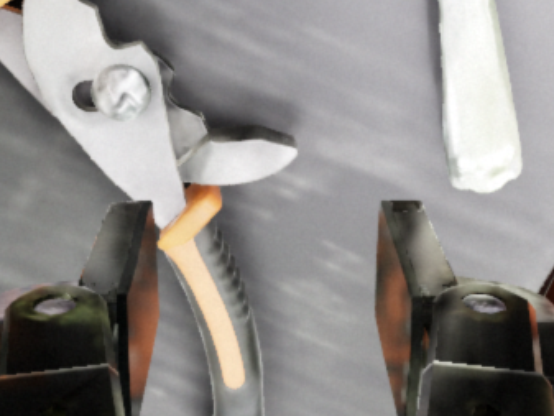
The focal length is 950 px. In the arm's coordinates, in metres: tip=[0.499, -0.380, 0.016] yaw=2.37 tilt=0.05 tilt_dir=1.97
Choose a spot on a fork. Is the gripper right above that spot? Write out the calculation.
Fork: pixel (480, 163)
Where the gripper would land: (254, 146)
Error right in the image: about 0.054 m
Error up in the image: about -0.009 m
Image right, in the arm's axes = (cos(yaw), sin(yaw)) = (cos(2.37), sin(2.37)) = (-0.717, 0.697)
Image up, in the arm's axes = (-sin(yaw), cos(yaw)) = (-0.697, -0.717)
Move = error right * image right + error up * image up = 0.054 * (-0.717, 0.697) + (-0.009) * (-0.697, -0.717) = (-0.032, 0.044) m
New position = tip + move = (0.499, -0.380) + (-0.032, 0.044) = (0.467, -0.336) m
Length of the move = sqrt((-0.032)^2 + 0.044^2) = 0.054 m
Lined up (within 0.02 m)? 0.054 >= 0.02, so no
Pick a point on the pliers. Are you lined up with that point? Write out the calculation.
Pliers: pixel (51, 50)
Where the gripper would land: (254, 146)
Error right in the image: about -0.044 m
Error up in the image: about 0.022 m
Image right, in the arm's axes = (cos(yaw), sin(yaw)) = (cos(2.37), sin(2.37)) = (-0.717, 0.697)
Image up, in the arm's axes = (-sin(yaw), cos(yaw)) = (-0.697, -0.717)
Move = error right * image right + error up * image up = -0.044 * (-0.717, 0.697) + 0.022 * (-0.697, -0.717) = (0.016, -0.046) m
New position = tip + move = (0.499, -0.380) + (0.016, -0.046) = (0.515, -0.426) m
Length of the move = sqrt(0.016^2 + (-0.046)^2) = 0.049 m
Lined up (within 0.02 m)? 0.049 >= 0.02, so no
